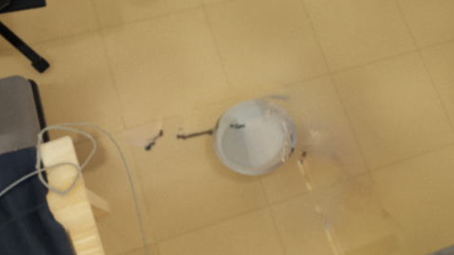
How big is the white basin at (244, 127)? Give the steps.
Actual size ≈ 29.5 cm
Edges: (211, 136), (296, 136)
Apparent size = 296 - 211 = 85 px
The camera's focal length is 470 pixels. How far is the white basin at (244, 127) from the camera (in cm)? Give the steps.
Depth = focal length × actual size / apparent size = 470 × 29.5 / 85 = 163.1 cm
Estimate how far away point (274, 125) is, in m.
1.72
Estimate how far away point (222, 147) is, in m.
1.66
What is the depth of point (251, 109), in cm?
167.6
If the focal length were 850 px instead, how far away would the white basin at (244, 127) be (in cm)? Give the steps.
Depth = focal length × actual size / apparent size = 850 × 29.5 / 85 = 295.0 cm
